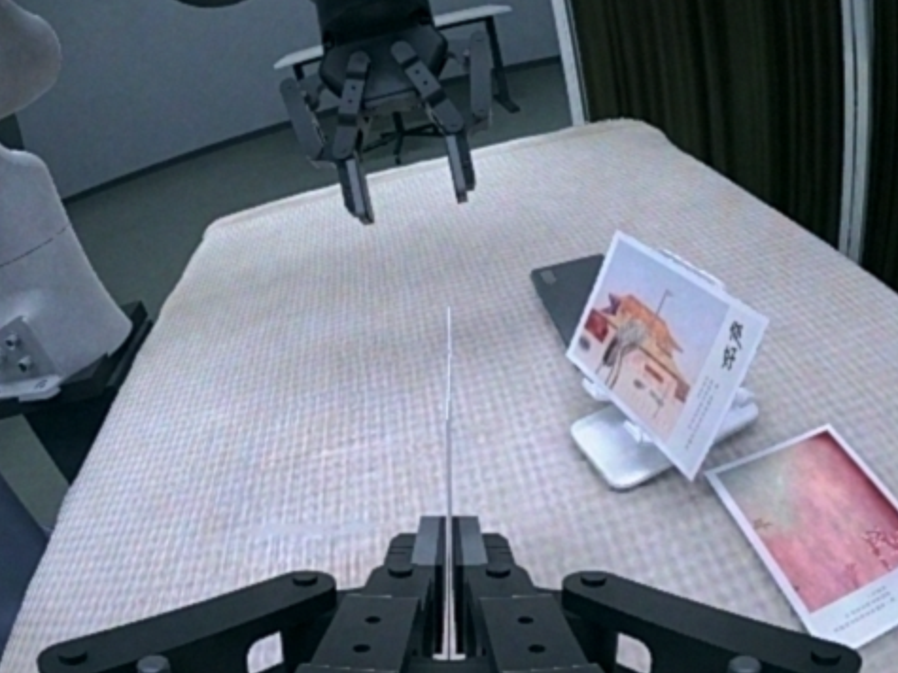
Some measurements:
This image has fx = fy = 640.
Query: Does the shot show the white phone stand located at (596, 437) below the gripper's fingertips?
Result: No.
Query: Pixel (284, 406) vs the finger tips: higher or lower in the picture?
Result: Pixel (284, 406) is higher in the picture.
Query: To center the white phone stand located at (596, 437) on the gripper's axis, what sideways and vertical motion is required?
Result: To center the white phone stand located at (596, 437) on the tool axis, the gripper moves 90 millimeters right and 14 millimeters down.
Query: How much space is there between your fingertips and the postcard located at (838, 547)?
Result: The postcard located at (838, 547) lies roughly 238 millimeters from the fingertips.
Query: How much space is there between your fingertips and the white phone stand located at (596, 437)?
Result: The white phone stand located at (596, 437) lies roughly 244 millimeters from the fingertips.
